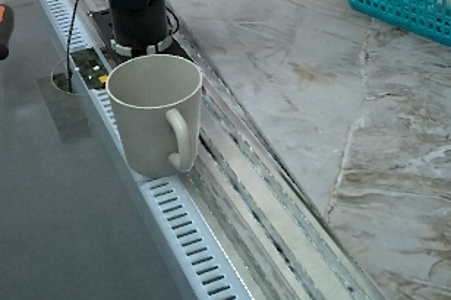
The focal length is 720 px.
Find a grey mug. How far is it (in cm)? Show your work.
Pixel: (163, 138)
Edge pixels: (153, 54), (153, 176)
Size in pixels = 176 - 54 = 122 px
Physical size ~ 11.4 cm
Depth = focal length * physical size / size in pixels = 720 * 11.4 / 122 = 67.3 cm
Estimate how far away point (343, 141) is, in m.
0.69
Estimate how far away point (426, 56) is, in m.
0.80
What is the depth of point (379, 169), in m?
0.65
